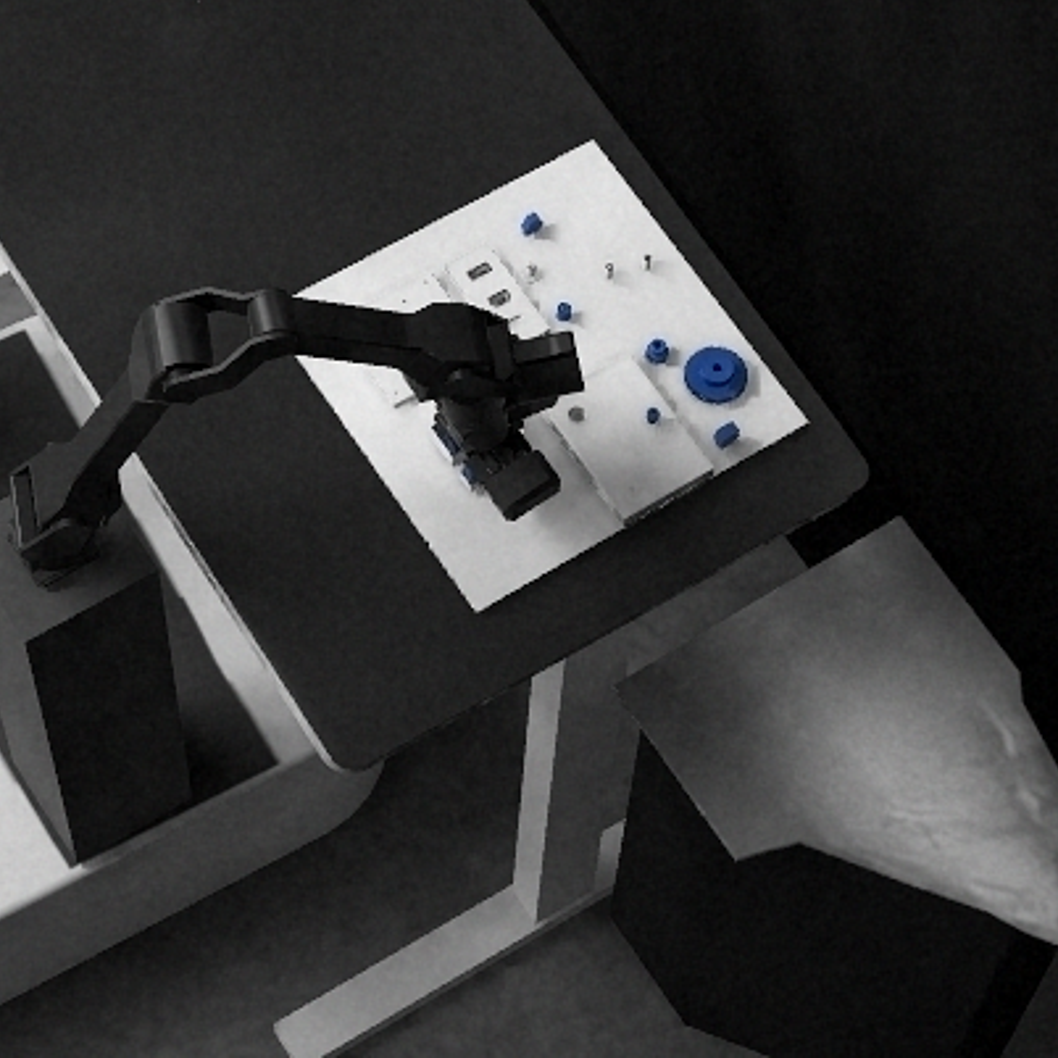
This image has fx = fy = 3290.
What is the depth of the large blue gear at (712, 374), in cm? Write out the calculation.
True span ≈ 6.3 cm
Endpoints: (684, 370), (747, 380)
Apparent span = sqrt((747 - 684)^2 + (380 - 370)^2) = 64 px
Depth = focal length * true span / apparent span = 3290 * 6.3 / 64 = 323.9 cm
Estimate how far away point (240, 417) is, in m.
3.17
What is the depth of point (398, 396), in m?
3.18
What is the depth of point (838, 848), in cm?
324.4
